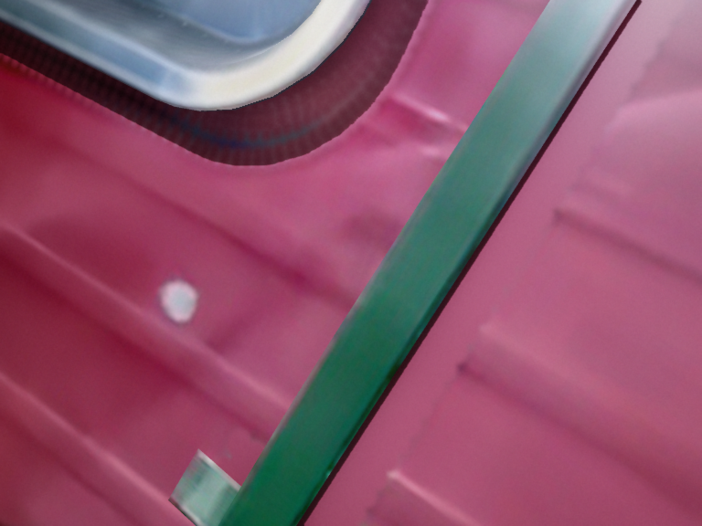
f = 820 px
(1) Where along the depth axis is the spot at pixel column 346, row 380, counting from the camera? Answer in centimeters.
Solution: Around 18.7cm.
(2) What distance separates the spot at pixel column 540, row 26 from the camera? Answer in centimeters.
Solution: Around 17.5cm.
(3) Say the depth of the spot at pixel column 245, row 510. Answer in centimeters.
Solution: Around 19.5cm.
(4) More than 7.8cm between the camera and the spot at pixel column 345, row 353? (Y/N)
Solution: Y.
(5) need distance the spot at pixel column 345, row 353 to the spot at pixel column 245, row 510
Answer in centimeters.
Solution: Around 4.5cm.
